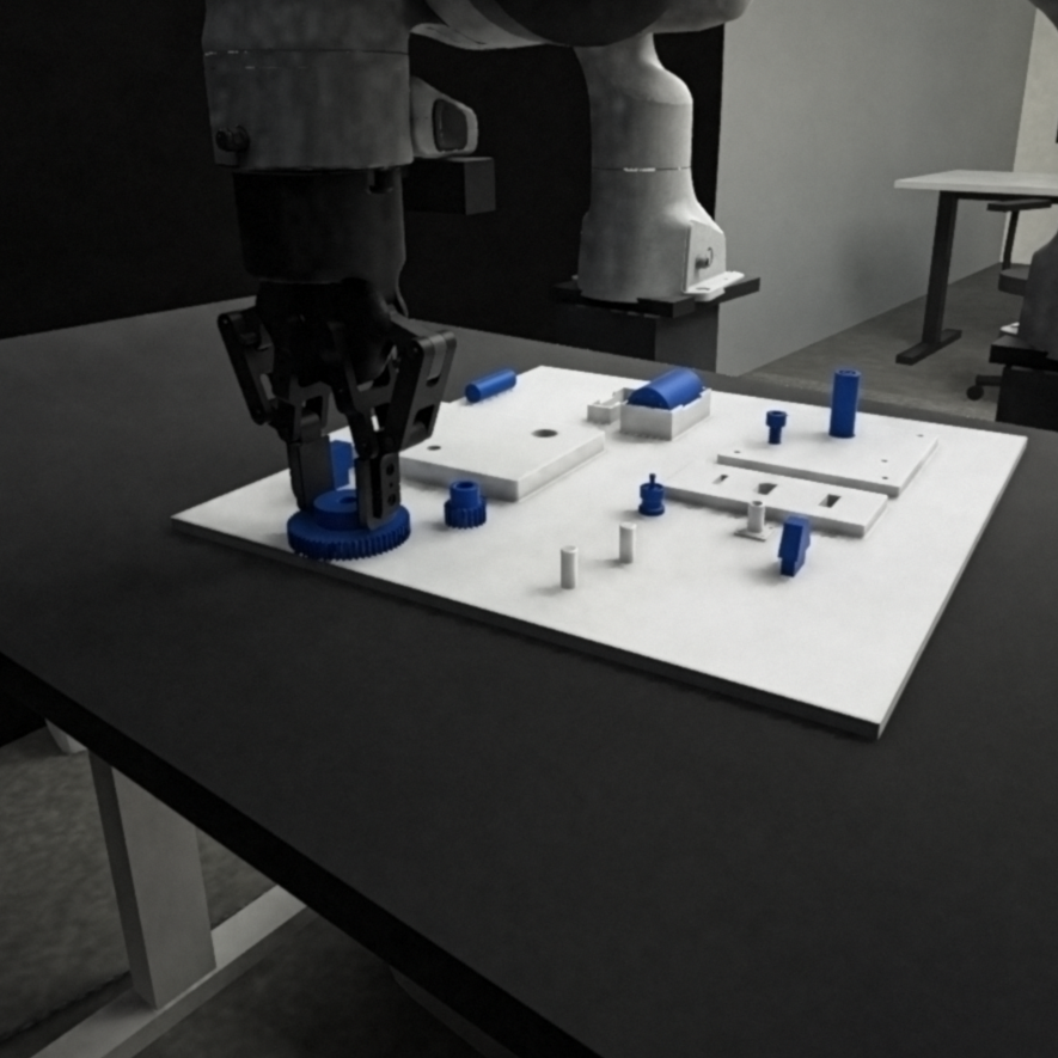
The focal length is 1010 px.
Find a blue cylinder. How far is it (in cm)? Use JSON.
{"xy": [843, 415], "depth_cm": 64.6}
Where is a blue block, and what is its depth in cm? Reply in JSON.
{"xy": [794, 549], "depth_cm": 47.5}
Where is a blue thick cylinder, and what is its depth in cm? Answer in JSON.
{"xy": [680, 380], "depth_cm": 69.7}
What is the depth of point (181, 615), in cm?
46.2
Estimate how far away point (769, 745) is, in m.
0.367
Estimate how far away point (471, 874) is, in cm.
30.6
